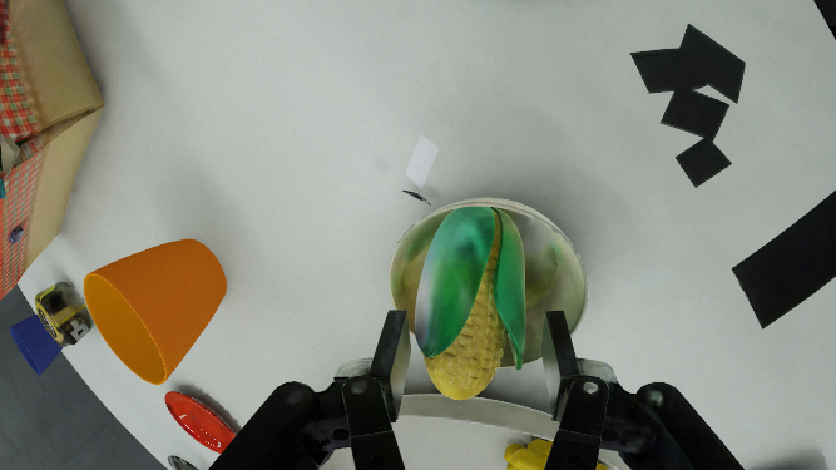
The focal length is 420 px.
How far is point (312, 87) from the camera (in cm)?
18.7
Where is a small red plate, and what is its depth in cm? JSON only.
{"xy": [214, 436], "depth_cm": 34.0}
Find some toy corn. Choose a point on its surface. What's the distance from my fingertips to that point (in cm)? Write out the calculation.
Where the fingertips would meet: pixel (475, 326), depth: about 15.8 cm
Toy corn: pixel (453, 280), depth: about 14.6 cm
Ahead = object depth - fingertip depth = 14.6 - 15.8 = -1.2 cm
Right of the fingertips: about -0.8 cm
Down from the fingertips: about -2.1 cm
Distance = sqrt(ahead^2 + right^2 + down^2) = sqrt((-1.2)^2 + (-0.8)^2 + (-2.1)^2) = 2.5 cm
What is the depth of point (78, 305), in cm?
31.5
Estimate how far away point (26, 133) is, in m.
0.143
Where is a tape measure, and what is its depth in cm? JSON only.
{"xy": [58, 315], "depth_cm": 28.8}
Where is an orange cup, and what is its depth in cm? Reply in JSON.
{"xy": [164, 292], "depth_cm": 18.4}
